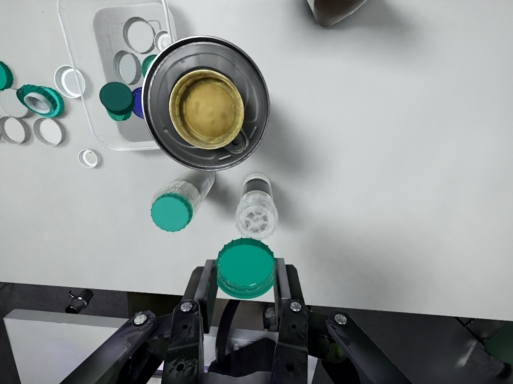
Relative to the jaws, the side-to-side position of the clear shaker at (259, 221) is 10 millimeters to the right.
Relative to the jaws, the side-to-side position of the white cap at (136, 32) is 149 millimeters to the left.
Relative to the jaws, the side-to-side position of the gold bottle cap at (211, 113) is 19 millimeters to the left.
Relative to the jaws, the side-to-side position of the green cap at (121, 101) is 165 millimeters to the left.
In the eye-in-hand camera, the up/down gap between the gripper's aim and the white cap at (136, 32) is 197 millimeters up.
